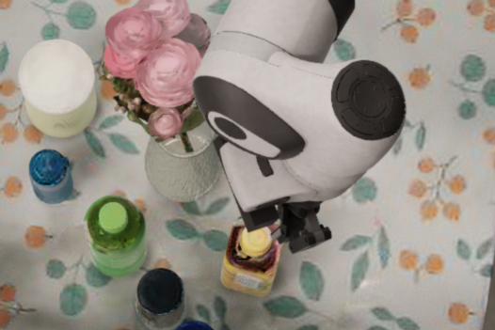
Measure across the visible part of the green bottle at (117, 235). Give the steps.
True span ≈ 6.1 cm
Edges: (85, 237), (145, 234)
Span in pixels = sqrt((145 - 85)^2 + (237 - 234)^2) = 60 px
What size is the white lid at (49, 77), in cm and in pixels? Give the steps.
True span ≈ 8.0 cm
Edges: (18, 77), (95, 77)
Span in pixels = 95 - 18 = 77 px
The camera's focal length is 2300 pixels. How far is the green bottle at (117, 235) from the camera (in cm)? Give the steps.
Distance = focal length * true span / span in pixels = 2300 * 6.1 / 60 = 233.8 cm
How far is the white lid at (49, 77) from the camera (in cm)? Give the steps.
Distance = focal length * true span / span in pixels = 2300 * 8.0 / 77 = 239.0 cm
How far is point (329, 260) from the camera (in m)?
2.539
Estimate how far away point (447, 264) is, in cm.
254.9
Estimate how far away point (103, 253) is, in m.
2.361
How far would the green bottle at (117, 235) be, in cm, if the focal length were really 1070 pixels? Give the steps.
Distance = focal length * true span / span in pixels = 1070 * 6.1 / 60 = 108.8 cm
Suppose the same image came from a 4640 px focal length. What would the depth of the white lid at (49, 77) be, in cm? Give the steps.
Distance = focal length * true span / span in pixels = 4640 * 8.0 / 77 = 482.1 cm
